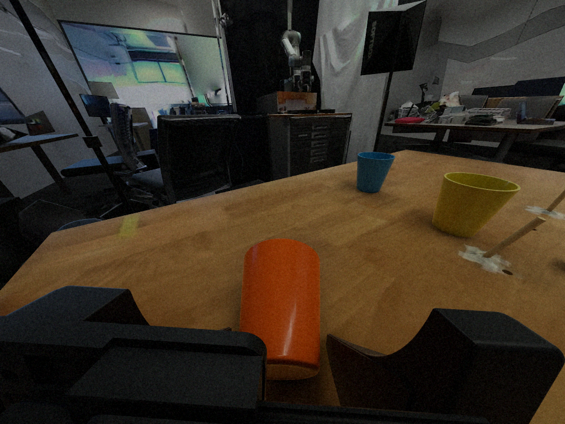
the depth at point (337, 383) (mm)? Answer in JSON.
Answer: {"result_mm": 107}
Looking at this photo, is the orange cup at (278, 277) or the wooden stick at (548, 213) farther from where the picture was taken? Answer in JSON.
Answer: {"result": "wooden stick"}
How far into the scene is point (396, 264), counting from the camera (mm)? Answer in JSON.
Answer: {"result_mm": 226}
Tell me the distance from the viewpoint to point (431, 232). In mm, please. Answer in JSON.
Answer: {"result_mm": 281}
